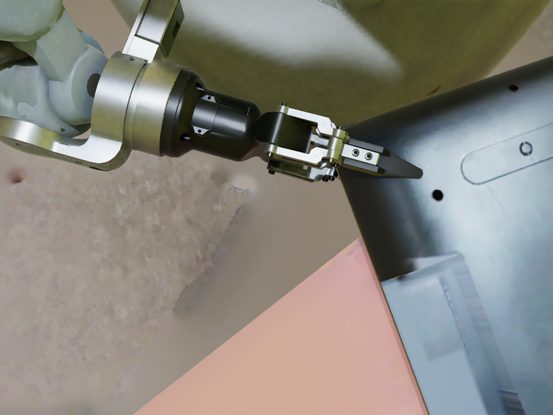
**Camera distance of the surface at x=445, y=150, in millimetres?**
622 mm

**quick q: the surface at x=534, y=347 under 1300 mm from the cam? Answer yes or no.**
yes

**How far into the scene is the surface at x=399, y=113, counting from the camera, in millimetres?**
643 mm

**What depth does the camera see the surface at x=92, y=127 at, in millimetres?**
625 mm

